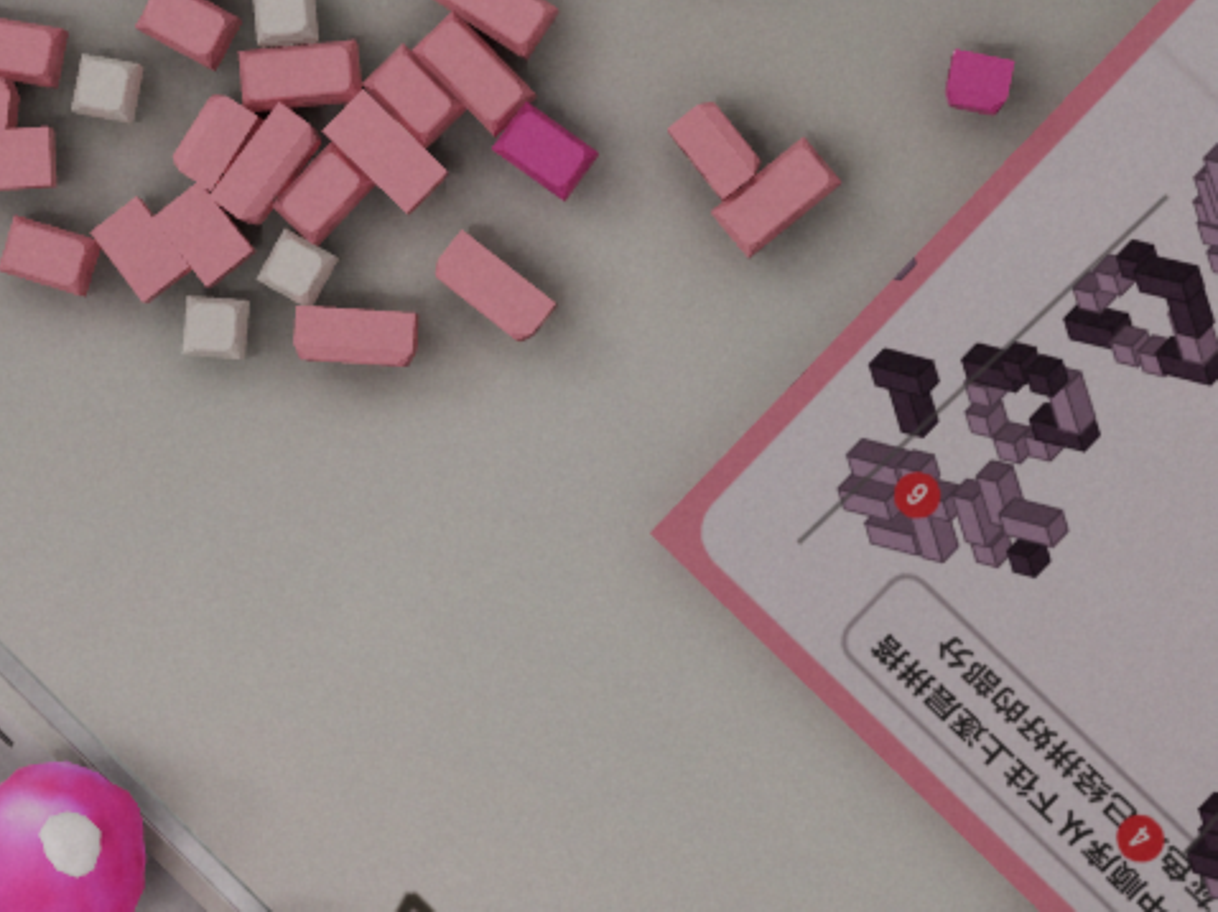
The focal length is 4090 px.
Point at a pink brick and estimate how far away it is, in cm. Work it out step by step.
Position in the image: (717, 166)
Endpoints: (686, 112), (743, 183)
Span in pixels = sqrt((743 - 686)^2 + (183 - 112)^2) = 91 px
Physical span ≈ 1.2 cm
Depth = focal length * physical span / span in pixels = 4090 * 1.2 / 91 = 53.9 cm
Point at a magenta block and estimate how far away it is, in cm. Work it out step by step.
Position in the image: (569, 154)
Endpoints: (508, 125), (582, 177)
Span in pixels = sqrt((582 - 508)^2 + (177 - 125)^2) = 90 px
Physical span ≈ 1.3 cm
Depth = focal length * physical span / span in pixels = 4090 * 1.3 / 90 = 59.1 cm
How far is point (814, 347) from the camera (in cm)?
56.4
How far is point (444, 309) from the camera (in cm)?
57.1
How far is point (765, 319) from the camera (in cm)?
56.6
